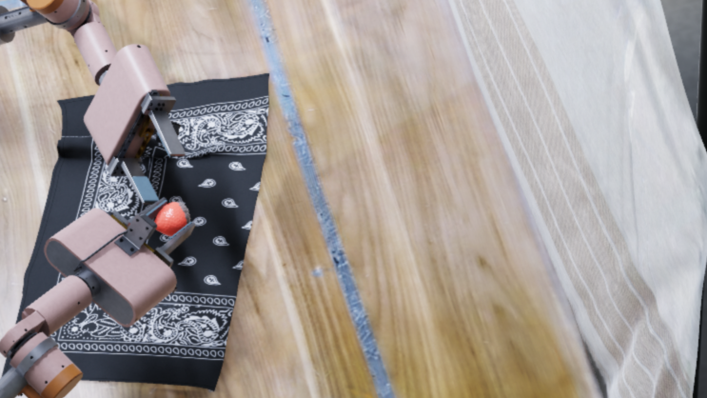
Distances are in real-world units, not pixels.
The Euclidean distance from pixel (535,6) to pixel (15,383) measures 0.75 m.
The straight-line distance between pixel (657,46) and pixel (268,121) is 1.11 m.
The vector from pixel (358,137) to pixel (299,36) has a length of 0.21 m.
